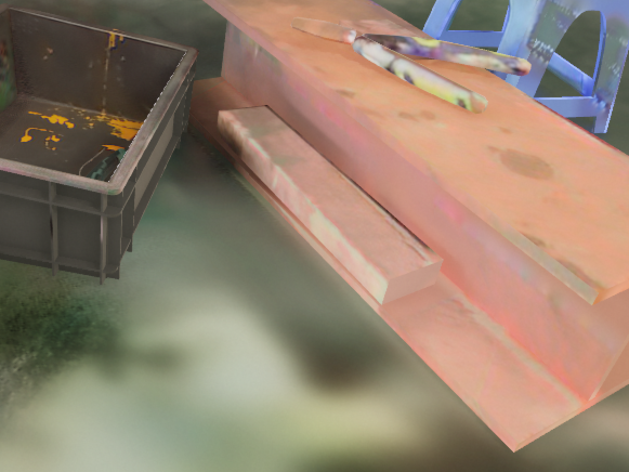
Between the rusty pinkish-brown bar seen at (273, 145) and the mottled handled cutter seen at (378, 54), the distance is 18.8 centimeters.
In this image, point (157, 86) is behind the mottled handled cutter seen at (378, 54) by roughly 17.0 centimeters.
The distance separating point (532, 370) and point (389, 259) is roughly 17.2 centimeters.
The rusty pinkish-brown bar seen at (273, 145) appears at a camera distance of 87.6 centimeters.
As for point (537, 235) and point (532, 370), the farther away is point (532, 370).
Looking through the camera, point (458, 305) is about 75.0 centimeters away.
Point (26, 172) has a depth from the camera of 62.2 centimeters.
